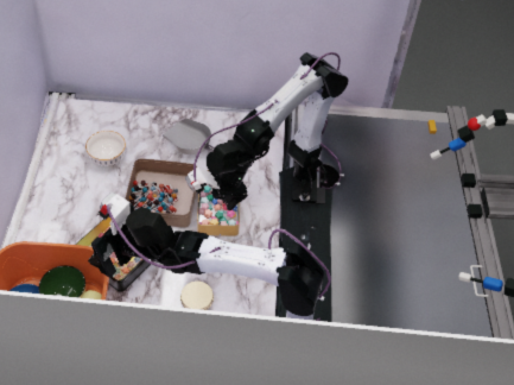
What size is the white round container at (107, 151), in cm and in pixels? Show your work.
Actual size: about 11.2 cm
Edges: (85, 147), (124, 147)
Size in pixels = 124 - 85 = 39 px
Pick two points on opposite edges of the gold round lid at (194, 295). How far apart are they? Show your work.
Actual size: about 8.4 cm
Edges: (180, 295), (213, 295)
Size in pixels = 213 - 180 = 33 px
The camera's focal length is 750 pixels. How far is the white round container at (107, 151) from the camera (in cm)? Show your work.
Depth = focal length * actual size / size in pixels = 750 * 11.2 / 39 = 215.4 cm
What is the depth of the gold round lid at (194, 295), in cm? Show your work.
Depth = focal length * actual size / size in pixels = 750 * 8.4 / 33 = 190.9 cm
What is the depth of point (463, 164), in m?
2.271
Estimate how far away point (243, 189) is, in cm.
191.5
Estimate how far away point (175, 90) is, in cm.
236.0
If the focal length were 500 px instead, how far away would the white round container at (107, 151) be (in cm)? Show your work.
Depth = focal length * actual size / size in pixels = 500 * 11.2 / 39 = 143.6 cm
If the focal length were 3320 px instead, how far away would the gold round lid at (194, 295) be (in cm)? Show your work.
Depth = focal length * actual size / size in pixels = 3320 * 8.4 / 33 = 845.1 cm
